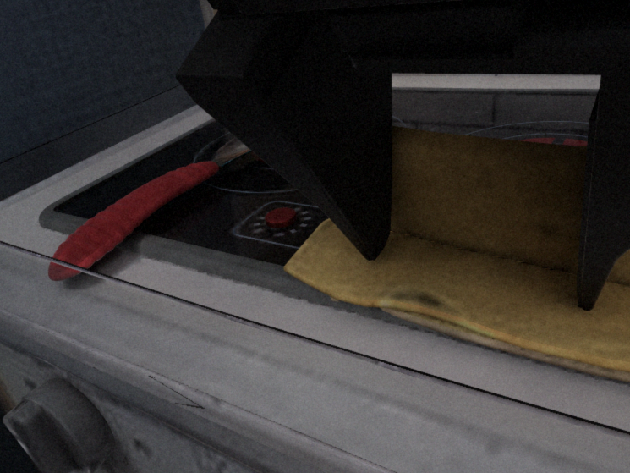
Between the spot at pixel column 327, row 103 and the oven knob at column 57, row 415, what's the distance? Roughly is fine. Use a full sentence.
Taking depth into account, the spot at pixel column 327, row 103 and the oven knob at column 57, row 415 are 16 centimetres apart.
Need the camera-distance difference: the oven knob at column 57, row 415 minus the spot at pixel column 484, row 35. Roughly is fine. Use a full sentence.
The oven knob at column 57, row 415 sits deeper in the scene than the spot at pixel column 484, row 35, by 13 centimetres.
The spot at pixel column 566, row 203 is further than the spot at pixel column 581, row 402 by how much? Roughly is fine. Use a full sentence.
The camera's distance to the spot at pixel column 566, row 203 is greater than its distance to the spot at pixel column 581, row 402 by 2 centimetres.
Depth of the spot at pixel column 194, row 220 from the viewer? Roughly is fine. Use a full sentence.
The scene depth at the spot at pixel column 194, row 220 is 22 centimetres.
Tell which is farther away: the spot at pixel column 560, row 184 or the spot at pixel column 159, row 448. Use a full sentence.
Between the spot at pixel column 560, row 184 and the spot at pixel column 159, row 448, the one lying at greater depth is the spot at pixel column 159, row 448.
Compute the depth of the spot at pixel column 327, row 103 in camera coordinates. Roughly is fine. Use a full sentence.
From the look of it, the spot at pixel column 327, row 103 is 14 centimetres from the camera.
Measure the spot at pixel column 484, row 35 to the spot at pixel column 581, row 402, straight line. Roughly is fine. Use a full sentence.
The straight-line distance between the spot at pixel column 484, row 35 and the spot at pixel column 581, row 402 is 9 centimetres.
